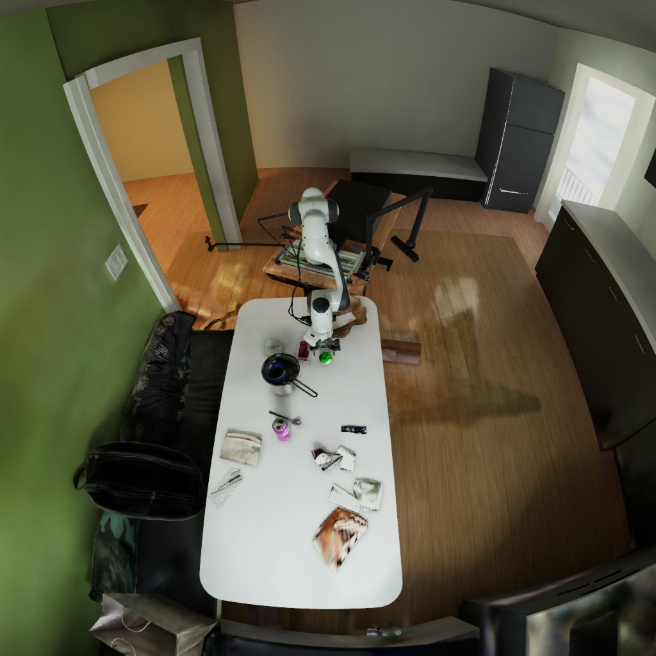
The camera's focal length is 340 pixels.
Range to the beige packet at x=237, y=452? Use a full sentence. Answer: From the lens, the beige packet at x=237, y=452 is about 1.32 meters away.
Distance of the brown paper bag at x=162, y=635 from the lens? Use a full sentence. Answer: The estimated depth of the brown paper bag at x=162, y=635 from the camera is 0.90 meters.
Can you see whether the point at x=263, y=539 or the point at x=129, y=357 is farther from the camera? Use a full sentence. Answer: Looking at the point at x=263, y=539 and the point at x=129, y=357, the one further back is the point at x=129, y=357.
